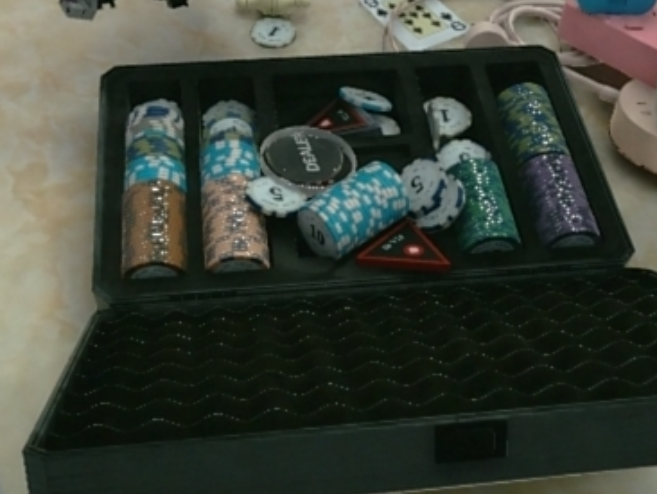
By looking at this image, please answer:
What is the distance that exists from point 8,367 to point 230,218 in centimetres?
16.7

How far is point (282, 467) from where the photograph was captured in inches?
13.36

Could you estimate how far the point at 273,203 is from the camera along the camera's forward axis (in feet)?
1.87

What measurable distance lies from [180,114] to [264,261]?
16.2cm

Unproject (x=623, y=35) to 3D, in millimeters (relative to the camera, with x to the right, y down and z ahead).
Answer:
(228, -163, 719)

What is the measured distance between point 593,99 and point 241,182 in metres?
0.33

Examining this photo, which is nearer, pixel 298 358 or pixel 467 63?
pixel 298 358

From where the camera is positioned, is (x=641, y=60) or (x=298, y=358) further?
(x=641, y=60)

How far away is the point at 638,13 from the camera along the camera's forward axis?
74.0 cm

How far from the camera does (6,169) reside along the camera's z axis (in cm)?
67.9

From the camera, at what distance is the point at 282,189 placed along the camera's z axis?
23.00 inches

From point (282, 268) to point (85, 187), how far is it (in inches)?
7.65

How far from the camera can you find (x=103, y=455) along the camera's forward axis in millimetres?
330

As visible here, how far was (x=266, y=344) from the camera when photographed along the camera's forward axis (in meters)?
0.46

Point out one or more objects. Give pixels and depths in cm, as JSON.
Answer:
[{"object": "brown poker chip roll", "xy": [155, 238], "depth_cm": 55.0}, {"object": "round dealer disc", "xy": [329, 164], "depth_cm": 60.1}, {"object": "black poker chip case", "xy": [528, 403], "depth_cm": 37.5}, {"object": "green poker chip roll", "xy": [489, 230], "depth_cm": 56.2}]

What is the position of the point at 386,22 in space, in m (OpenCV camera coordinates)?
(0.051, -0.194, 0.809)

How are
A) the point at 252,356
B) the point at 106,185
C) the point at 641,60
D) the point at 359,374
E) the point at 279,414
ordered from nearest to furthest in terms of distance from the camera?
the point at 279,414 → the point at 359,374 → the point at 252,356 → the point at 106,185 → the point at 641,60

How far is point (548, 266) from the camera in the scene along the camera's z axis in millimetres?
564
